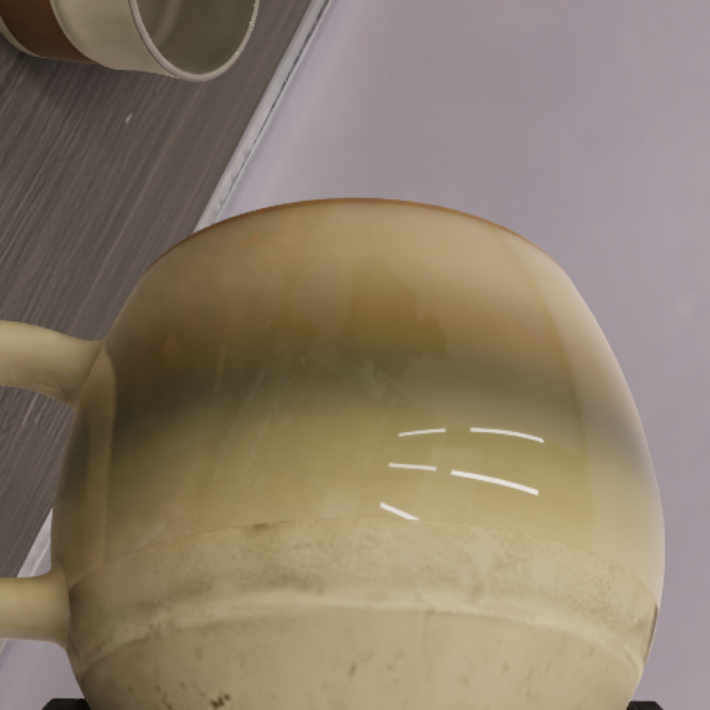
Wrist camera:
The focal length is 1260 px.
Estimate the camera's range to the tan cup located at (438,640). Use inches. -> That's 6.6 inches.
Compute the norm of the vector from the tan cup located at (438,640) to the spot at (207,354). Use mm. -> I get 53 millimetres.
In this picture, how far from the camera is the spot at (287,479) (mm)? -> I'd estimate 170 millimetres.
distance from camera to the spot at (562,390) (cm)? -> I'd estimate 18.6 centimetres.
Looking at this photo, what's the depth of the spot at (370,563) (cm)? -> Close to 16.6 centimetres.
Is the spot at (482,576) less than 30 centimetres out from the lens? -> yes
